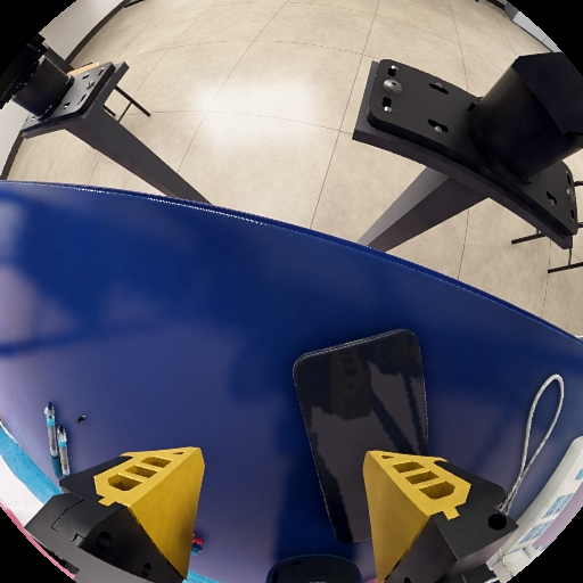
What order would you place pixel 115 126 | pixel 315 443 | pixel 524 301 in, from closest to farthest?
pixel 315 443 < pixel 115 126 < pixel 524 301

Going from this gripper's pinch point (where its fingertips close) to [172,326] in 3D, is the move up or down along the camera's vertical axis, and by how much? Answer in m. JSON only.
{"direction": "up", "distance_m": 0.060}

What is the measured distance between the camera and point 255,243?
0.139m

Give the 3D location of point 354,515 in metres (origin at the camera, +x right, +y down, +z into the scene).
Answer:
(0.043, 0.152, 0.118)

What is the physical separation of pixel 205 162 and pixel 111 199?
0.887 metres

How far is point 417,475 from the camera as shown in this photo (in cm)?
6.3

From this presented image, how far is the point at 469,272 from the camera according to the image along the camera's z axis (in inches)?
31.71

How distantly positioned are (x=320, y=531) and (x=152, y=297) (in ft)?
0.729

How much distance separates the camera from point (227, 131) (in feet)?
2.864

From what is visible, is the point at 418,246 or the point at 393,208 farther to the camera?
the point at 418,246

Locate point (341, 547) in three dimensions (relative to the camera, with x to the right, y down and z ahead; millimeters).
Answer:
(44, 226, 134)

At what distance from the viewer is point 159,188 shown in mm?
447

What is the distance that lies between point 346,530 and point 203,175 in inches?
41.86

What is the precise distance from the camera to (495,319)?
128 millimetres

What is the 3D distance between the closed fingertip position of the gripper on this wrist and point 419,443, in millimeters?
87

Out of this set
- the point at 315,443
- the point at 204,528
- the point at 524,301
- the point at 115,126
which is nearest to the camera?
the point at 315,443

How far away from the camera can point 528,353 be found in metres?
0.125

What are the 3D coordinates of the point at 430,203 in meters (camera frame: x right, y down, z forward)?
(0.139, -0.088, 0.212)

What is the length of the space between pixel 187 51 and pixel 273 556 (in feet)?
6.350

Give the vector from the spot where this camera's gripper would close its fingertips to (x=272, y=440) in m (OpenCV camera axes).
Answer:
(-0.008, 0.012, 0.041)

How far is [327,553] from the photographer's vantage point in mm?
135

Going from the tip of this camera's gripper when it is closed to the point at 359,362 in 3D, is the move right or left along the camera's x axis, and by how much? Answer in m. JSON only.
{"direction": "right", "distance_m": 0.040}

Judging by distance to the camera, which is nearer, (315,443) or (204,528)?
(315,443)

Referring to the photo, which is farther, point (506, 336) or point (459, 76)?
point (459, 76)

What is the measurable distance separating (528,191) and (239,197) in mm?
886

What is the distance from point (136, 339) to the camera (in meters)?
0.144

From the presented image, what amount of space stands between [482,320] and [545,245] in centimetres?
133.8
